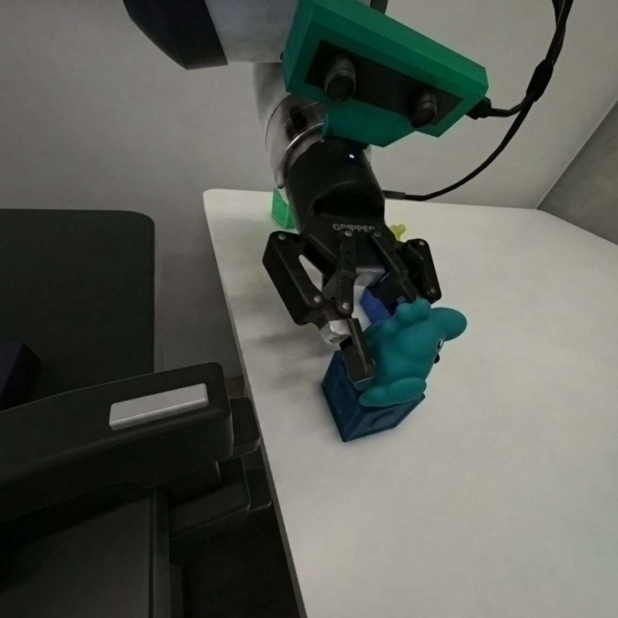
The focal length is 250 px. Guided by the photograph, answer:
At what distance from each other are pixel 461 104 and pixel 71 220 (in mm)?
287

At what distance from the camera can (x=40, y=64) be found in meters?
0.37

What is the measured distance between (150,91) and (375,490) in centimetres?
62.4

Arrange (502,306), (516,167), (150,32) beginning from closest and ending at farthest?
1. (150,32)
2. (502,306)
3. (516,167)

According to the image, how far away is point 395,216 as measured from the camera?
25.11 inches

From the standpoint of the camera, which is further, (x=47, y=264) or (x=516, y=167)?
(x=516, y=167)

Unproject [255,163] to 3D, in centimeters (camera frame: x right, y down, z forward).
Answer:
(-11.4, -30.4, 55.1)

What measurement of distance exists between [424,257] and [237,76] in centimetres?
48.2

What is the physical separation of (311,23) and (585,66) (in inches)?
39.63

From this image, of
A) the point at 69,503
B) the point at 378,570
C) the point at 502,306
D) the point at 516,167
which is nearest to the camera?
the point at 69,503

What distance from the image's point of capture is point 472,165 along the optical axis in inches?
29.75

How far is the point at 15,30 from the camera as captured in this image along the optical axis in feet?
1.15

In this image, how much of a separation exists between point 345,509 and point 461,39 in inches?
32.26

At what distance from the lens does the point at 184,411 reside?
0.06 m

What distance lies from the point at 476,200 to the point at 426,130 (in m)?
0.83

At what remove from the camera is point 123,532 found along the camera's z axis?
0.07 metres

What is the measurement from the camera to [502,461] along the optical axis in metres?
0.21

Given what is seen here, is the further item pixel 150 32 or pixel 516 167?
pixel 516 167

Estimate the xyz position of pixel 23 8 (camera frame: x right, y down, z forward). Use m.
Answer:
(-0.363, -0.379, 0.341)

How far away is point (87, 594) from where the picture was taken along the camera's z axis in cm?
6.2

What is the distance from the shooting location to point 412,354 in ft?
0.47

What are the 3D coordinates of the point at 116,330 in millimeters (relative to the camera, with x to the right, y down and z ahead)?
(-94, 11, 123)
